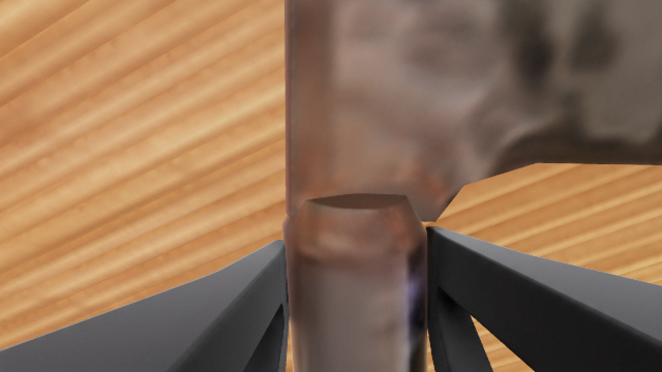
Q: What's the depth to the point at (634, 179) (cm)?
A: 12.5 centimetres.
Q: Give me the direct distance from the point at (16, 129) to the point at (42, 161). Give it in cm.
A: 1.0 centimetres.
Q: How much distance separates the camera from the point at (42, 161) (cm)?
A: 12.1 centimetres.
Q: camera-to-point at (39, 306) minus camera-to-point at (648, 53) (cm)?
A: 7.4 centimetres.
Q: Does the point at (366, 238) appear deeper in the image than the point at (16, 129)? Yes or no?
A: No.
